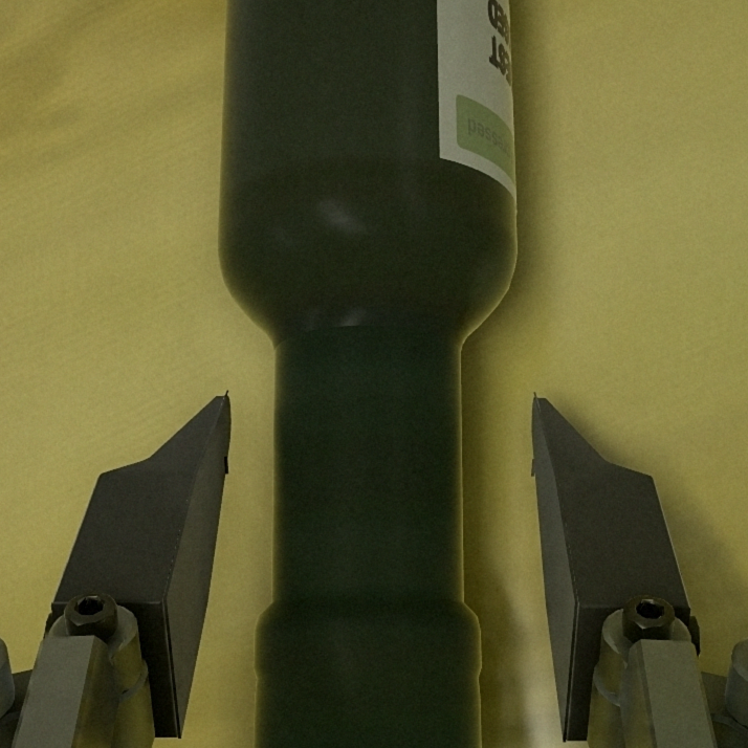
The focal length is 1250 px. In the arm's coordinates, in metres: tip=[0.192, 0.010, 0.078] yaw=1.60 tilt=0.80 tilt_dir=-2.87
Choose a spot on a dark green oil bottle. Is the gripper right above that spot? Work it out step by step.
Dark green oil bottle: pixel (361, 63)
Spot straight below the gripper: (391, 422)
Gap right in the picture ≈ 0.005 m (measured in the arm's xy plane; from this camera angle, the point appears left of the landing spot)
Gap up in the picture ≈ 0.044 m
Picture right, in the arm's axes = (cos(yaw), sin(yaw)) = (cos(1.60), sin(1.60)) = (-0.029, 1.000)
Picture up, in the arm's axes = (-sin(yaw), cos(yaw)) = (-1.000, -0.029)
Move = gap right × picture right + gap up × picture up = 0.005 × (-0.029, 1.000) + 0.044 × (-1.000, -0.029) = (-0.044, 0.004) m
Goal = tip + move = (0.192, 0.010) + (-0.044, 0.004) = (0.148, 0.014) m
Length of the move = √((-0.044)² + 0.004²) = 0.044 m
Lined up (within 0.02 m)? 0.044 ≥ 0.02, so no
